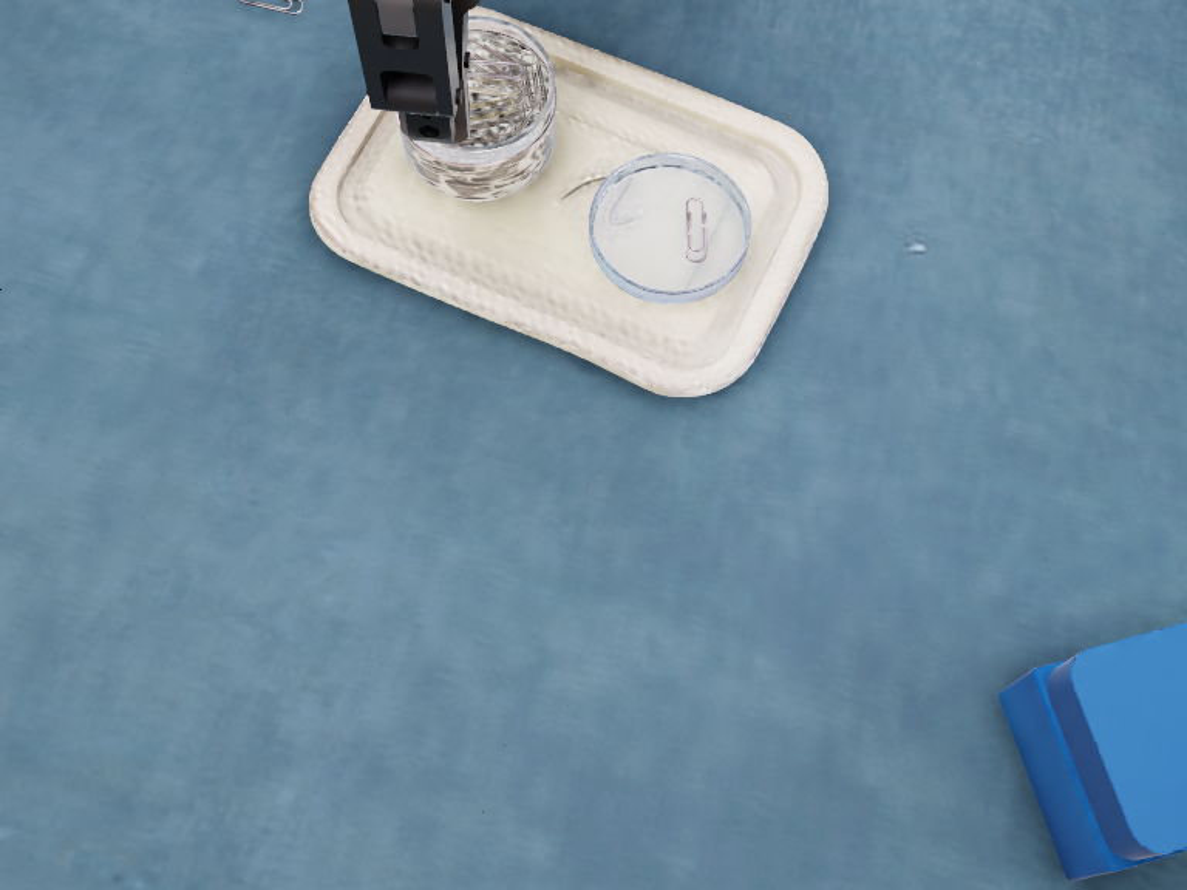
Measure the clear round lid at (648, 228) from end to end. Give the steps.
True span: about 6.1 cm
Edges: (589, 228), (750, 228)
Span in the image = 750 - 589 = 161 px
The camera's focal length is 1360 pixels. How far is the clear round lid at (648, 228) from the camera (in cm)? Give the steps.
Distance = focal length * true span / span in the image = 1360 * 6.1 / 161 = 51.5 cm
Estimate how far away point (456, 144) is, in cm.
49.6
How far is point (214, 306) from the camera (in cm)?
50.8
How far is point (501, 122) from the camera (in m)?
0.499
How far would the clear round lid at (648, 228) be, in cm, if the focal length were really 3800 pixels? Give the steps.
Distance = focal length * true span / span in the image = 3800 * 6.1 / 161 = 144.0 cm
